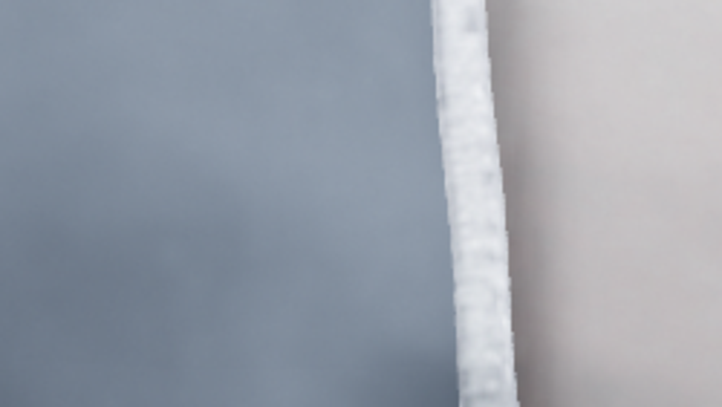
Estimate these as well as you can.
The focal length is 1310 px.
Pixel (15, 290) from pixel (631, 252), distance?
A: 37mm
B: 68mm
B
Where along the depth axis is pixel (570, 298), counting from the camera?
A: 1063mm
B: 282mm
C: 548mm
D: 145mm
D
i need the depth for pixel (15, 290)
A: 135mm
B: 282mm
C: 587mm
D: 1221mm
A
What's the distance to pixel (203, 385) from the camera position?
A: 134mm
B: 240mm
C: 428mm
A
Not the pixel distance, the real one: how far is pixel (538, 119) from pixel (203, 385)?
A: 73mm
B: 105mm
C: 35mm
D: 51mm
D
